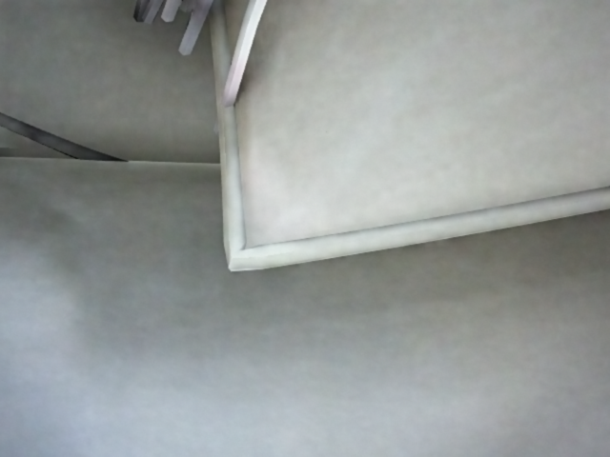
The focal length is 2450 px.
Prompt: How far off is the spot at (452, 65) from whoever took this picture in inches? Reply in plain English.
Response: Estimated at 25.2 inches.

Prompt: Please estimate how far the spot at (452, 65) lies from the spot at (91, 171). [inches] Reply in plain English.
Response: 5.2 inches

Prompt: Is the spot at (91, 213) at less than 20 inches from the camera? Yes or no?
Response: No

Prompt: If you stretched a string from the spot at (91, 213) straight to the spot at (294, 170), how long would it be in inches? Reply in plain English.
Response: The distance is about 3.5 inches.

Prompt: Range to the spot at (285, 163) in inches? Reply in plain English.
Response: I'd say 25.0 inches.

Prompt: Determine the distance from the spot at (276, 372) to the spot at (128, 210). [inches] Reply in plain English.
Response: Best guess: 2.7 inches.

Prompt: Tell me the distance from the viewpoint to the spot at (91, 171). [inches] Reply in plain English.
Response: 28.4 inches from the camera.

